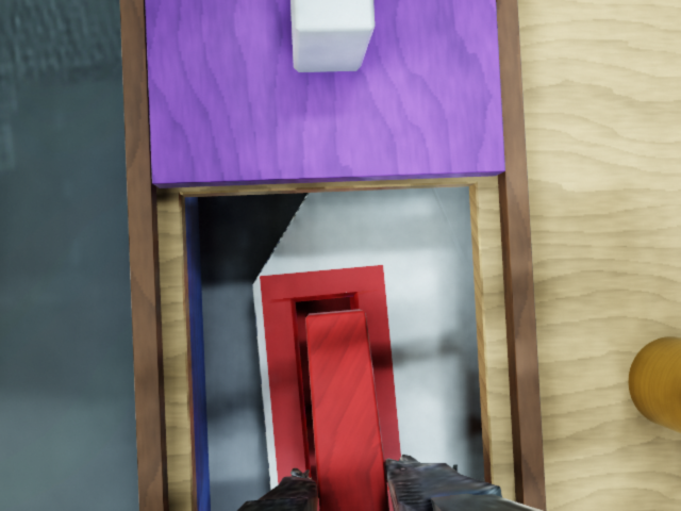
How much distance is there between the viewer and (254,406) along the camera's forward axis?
0.182 meters

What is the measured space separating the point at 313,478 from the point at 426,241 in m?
0.071

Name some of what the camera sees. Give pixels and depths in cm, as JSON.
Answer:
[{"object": "red block", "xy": [335, 421], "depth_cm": 13.8}]

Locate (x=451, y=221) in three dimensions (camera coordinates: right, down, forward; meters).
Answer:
(0.029, -0.009, 0.173)

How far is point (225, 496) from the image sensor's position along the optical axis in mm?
181

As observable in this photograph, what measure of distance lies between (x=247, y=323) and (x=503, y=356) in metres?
0.073

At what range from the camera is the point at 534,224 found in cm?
14.6

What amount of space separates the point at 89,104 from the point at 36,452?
9.7 cm

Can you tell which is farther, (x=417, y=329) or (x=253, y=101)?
(x=417, y=329)

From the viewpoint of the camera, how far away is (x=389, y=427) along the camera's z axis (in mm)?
170

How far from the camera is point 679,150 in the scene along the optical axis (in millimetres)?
149

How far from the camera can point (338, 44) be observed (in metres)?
0.121

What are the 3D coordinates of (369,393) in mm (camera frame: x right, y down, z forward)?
(6, 29, 141)

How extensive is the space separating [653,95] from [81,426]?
0.551 feet

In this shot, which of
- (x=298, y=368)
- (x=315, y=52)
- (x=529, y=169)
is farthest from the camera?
(x=298, y=368)

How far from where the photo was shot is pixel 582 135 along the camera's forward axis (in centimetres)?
14.8

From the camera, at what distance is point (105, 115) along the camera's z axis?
7.30 inches
